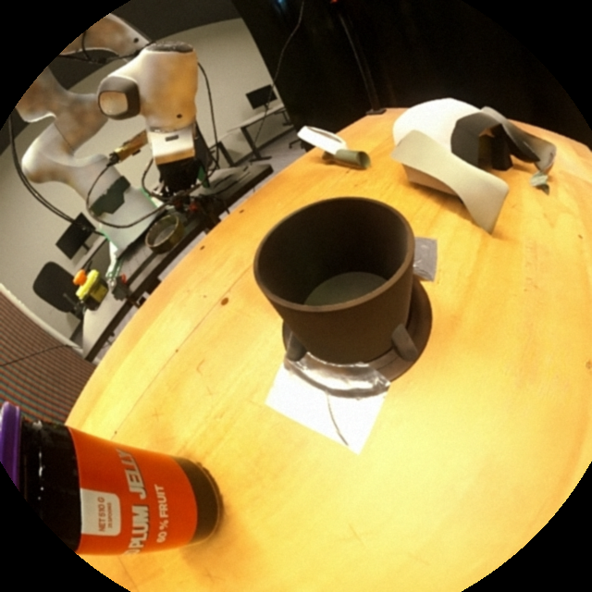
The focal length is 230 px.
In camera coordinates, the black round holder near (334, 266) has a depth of 171 millimetres.
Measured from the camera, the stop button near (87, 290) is 395 millimetres away.
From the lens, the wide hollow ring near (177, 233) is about 392 millimetres away.
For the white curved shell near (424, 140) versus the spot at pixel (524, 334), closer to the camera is the spot at pixel (524, 334).
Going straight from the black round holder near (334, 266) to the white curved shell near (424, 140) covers 150 millimetres.
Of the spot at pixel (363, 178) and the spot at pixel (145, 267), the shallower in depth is the spot at pixel (363, 178).
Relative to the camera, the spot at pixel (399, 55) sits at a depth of 341 millimetres.
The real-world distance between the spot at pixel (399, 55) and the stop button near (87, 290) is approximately 996 millimetres.
